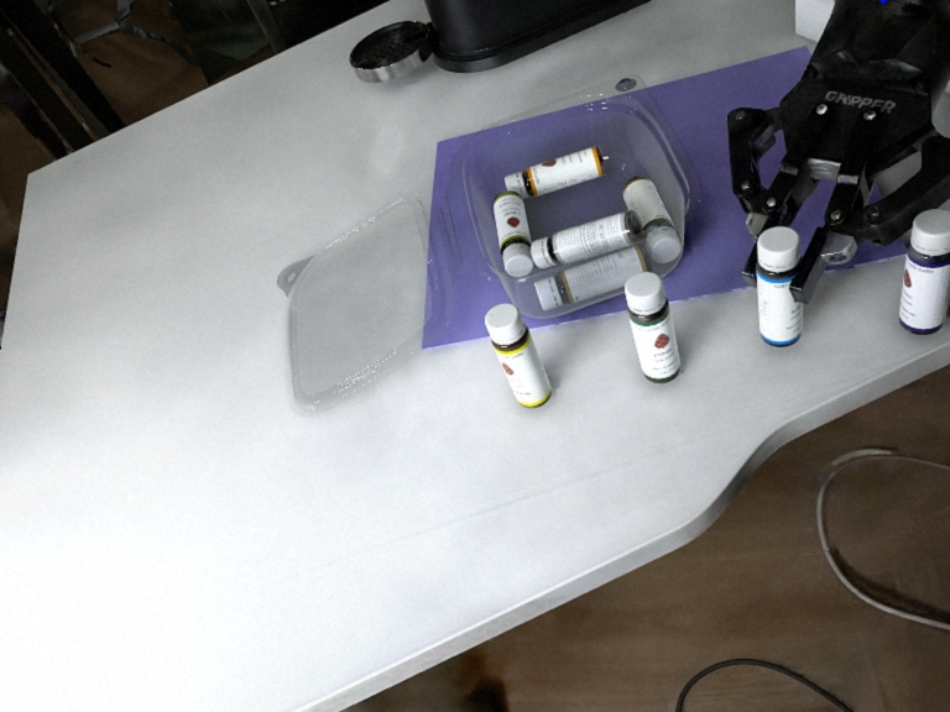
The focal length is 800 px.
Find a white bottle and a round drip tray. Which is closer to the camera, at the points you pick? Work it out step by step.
White bottle: pixel (782, 315), depth ≈ 44.9 cm
Round drip tray: pixel (412, 51), depth ≈ 80.9 cm
Comparison: 44.9 < 80.9
Answer: white bottle
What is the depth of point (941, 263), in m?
0.415
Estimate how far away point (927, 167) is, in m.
0.408
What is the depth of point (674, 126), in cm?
64.9
